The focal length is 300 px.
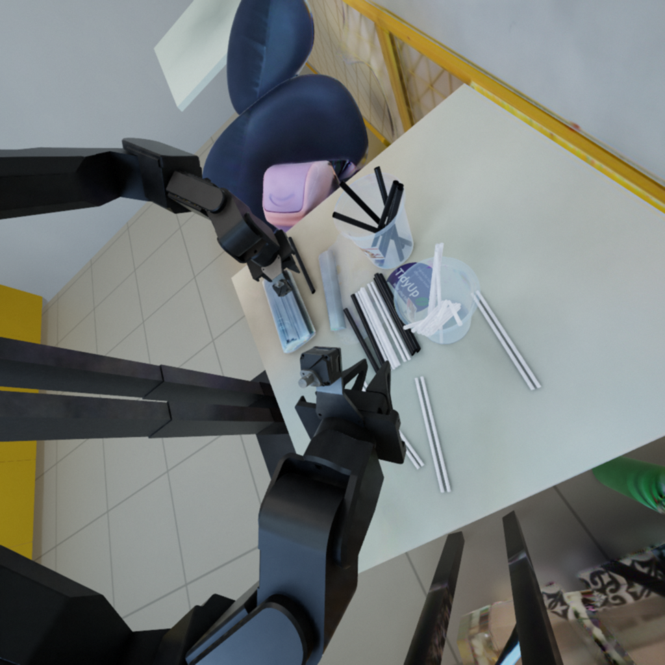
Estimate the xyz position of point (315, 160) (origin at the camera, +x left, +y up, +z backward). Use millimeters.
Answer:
(60, 602, -1042)

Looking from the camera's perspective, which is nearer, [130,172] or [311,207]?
[130,172]

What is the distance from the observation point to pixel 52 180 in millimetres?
479

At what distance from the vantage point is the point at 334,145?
1.03m

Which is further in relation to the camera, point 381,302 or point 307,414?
point 381,302

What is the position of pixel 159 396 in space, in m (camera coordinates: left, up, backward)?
(0.403, -0.149, -0.695)

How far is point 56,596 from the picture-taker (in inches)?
10.37

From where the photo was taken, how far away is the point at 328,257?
75.0cm

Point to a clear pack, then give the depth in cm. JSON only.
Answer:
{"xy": [347, 261], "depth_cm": 73.9}

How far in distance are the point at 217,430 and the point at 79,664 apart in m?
0.50

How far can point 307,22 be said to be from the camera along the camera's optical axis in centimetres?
82.7

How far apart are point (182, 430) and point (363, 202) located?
2.074ft

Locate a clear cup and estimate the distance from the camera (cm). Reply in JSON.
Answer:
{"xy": [393, 249], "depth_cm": 60.3}

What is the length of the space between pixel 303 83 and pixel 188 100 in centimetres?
89.0

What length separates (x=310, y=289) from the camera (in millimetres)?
756

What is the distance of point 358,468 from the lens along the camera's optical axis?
0.747 ft

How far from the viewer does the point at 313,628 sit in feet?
0.65

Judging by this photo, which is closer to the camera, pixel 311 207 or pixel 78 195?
pixel 78 195

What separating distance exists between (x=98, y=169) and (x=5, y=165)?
0.14 metres
